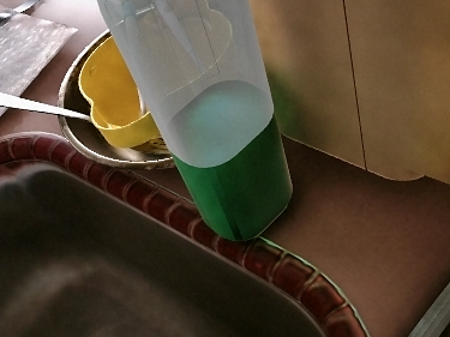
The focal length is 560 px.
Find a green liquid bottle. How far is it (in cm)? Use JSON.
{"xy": [226, 90], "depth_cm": 24.0}
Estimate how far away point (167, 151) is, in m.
0.375
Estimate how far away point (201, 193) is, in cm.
29.5
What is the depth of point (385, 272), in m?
0.297
